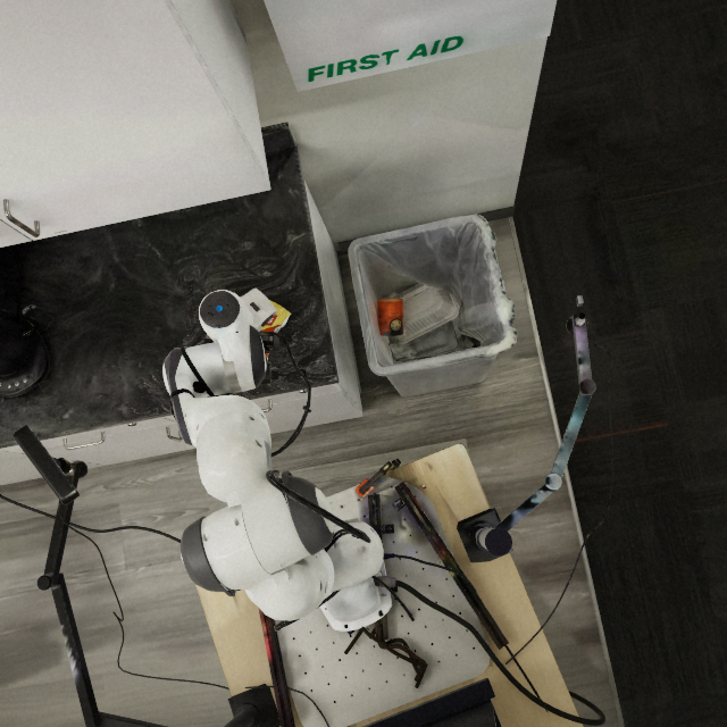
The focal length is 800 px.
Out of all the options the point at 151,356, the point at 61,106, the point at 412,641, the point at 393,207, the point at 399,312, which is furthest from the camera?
the point at 393,207

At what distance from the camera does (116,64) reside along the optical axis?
1.04 m

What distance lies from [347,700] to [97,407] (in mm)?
892

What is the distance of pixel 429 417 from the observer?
8.867 ft

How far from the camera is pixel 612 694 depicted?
2.48 meters

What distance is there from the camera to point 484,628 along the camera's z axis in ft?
5.65

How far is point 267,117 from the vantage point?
187.2 centimetres

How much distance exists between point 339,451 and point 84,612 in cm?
101.9

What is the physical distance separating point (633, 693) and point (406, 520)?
122.0cm

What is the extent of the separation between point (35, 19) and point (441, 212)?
184.0 centimetres

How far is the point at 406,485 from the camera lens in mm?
1766

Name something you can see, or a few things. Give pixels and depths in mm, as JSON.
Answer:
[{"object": "black kettle", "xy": [13, 332], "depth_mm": 1890}, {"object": "bin liner", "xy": [398, 262], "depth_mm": 2176}, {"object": "orange cylindrical container", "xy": [394, 306], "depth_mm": 2319}]

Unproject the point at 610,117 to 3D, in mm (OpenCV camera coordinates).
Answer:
(872, -868, 2826)

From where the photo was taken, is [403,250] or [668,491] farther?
[668,491]

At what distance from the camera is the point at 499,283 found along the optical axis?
2037 millimetres

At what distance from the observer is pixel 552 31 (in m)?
2.91

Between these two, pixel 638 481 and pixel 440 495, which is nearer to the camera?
pixel 440 495

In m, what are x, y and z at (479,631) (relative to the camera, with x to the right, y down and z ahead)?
(0.249, 0.572, 1.713)
